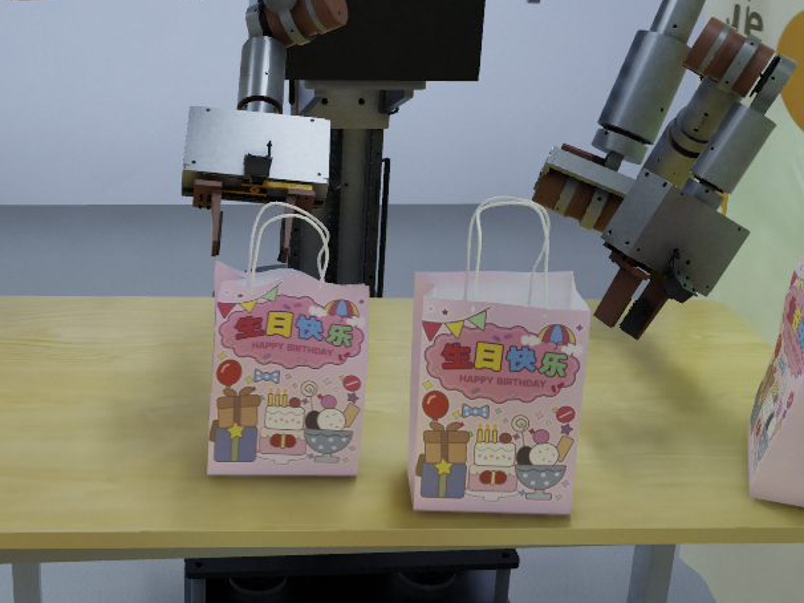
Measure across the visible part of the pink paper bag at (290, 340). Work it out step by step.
Real size ~ 14.8 cm
Edges: (213, 337), (368, 343)
Size in the image = sqrt((368 - 213)**2 + (343 - 337)**2) = 155 px
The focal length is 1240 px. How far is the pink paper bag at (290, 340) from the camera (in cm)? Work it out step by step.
Distance from the camera = focal length * real size / size in the image = 1240 * 14.8 / 155 = 118.4 cm
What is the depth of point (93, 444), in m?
1.278
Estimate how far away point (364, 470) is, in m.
1.245
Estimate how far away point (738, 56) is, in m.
1.234
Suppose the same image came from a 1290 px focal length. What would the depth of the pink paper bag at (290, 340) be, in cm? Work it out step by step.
Distance from the camera = focal length * real size / size in the image = 1290 * 14.8 / 155 = 123.2 cm
